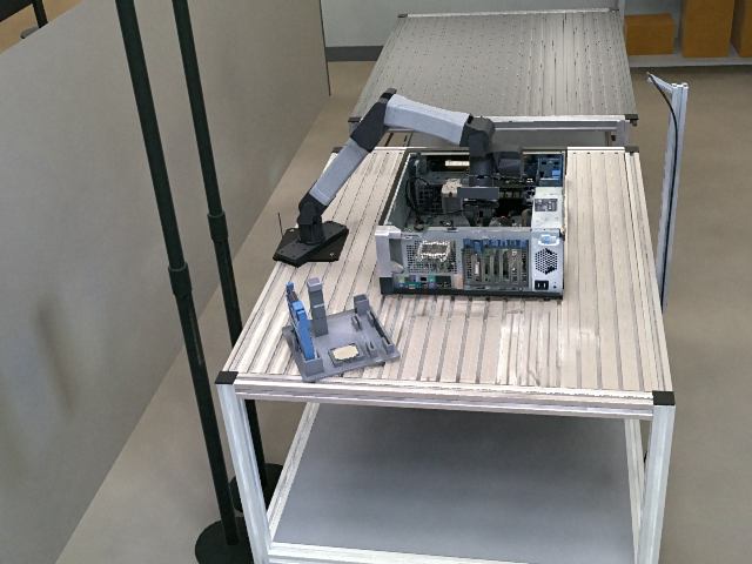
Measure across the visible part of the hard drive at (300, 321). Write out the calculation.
Actual size ≈ 16.7 cm
Edge pixels: (291, 282), (310, 360)
Apparent size = sqrt((310 - 291)^2 + (360 - 282)^2) = 80 px
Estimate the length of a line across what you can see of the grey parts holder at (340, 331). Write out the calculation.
Actual size ≈ 21.2 cm
Edge pixels: (313, 278), (352, 369)
Apparent size = sqrt((352 - 313)^2 + (369 - 278)^2) = 99 px
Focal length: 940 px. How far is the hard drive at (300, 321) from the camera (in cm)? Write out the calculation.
Depth = focal length * actual size / apparent size = 940 * 16.7 / 80 = 196.2 cm
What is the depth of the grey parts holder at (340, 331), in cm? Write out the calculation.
Depth = focal length * actual size / apparent size = 940 * 21.2 / 99 = 201.3 cm
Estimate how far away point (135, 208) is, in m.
2.862
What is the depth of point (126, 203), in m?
2.799
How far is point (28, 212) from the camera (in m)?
2.286
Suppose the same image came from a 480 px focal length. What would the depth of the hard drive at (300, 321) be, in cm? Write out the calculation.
Depth = focal length * actual size / apparent size = 480 * 16.7 / 80 = 100.2 cm
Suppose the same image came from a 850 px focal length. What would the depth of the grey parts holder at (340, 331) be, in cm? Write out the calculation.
Depth = focal length * actual size / apparent size = 850 * 21.2 / 99 = 182.0 cm
